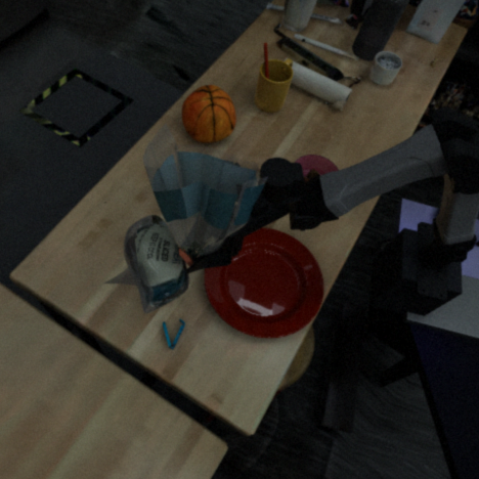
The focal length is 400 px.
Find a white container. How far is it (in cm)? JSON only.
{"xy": [388, 71], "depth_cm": 113.4}
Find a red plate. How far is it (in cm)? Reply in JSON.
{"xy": [281, 287], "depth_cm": 87.4}
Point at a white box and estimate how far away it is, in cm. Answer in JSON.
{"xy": [433, 25], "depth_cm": 124.9}
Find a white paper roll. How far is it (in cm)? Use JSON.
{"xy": [331, 91], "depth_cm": 109.5}
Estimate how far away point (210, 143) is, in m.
1.04
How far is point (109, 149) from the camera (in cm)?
225.3
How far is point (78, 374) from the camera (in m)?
0.77
